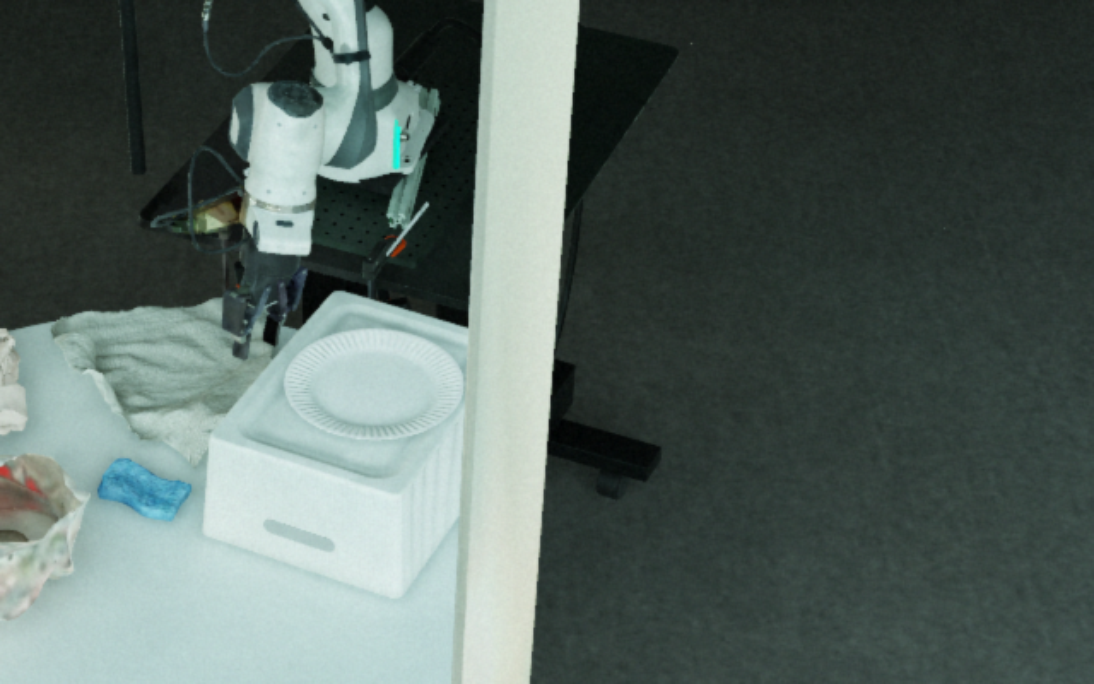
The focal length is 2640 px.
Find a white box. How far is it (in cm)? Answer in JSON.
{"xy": [327, 524], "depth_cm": 327.6}
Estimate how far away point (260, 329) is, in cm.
372.1
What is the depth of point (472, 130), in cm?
394.0
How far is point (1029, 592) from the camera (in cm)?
449.3
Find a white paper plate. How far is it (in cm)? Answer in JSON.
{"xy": [346, 397], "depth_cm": 336.2}
